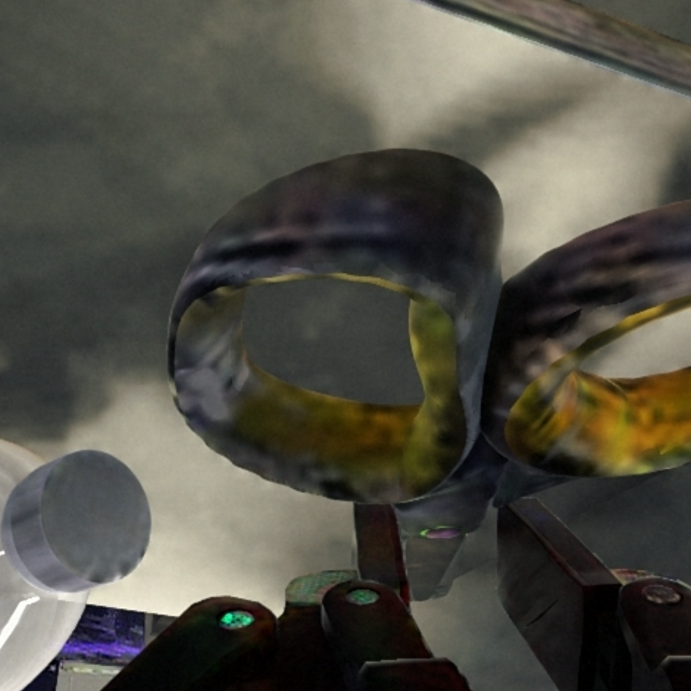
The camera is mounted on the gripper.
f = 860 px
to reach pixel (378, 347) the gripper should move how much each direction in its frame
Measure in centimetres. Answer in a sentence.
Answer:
Move 1.3 centimetres to the left, 3.7 centimetres up and 0.9 centimetres forward.
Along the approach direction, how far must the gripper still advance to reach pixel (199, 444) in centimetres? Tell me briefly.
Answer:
Looks like 4.5 centimetres.
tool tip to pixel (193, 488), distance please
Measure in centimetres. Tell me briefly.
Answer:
About 8.6 centimetres straight-line.
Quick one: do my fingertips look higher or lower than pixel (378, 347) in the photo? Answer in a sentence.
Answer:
The fingertips are lower in the photo.
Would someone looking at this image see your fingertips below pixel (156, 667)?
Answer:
No.
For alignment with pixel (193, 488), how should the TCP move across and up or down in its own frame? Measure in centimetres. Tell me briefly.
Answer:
Move 5.5 centimetres to the left and 1.7 centimetres down.
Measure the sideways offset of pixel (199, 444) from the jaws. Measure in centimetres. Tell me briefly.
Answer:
Probably 5.1 centimetres to the left.
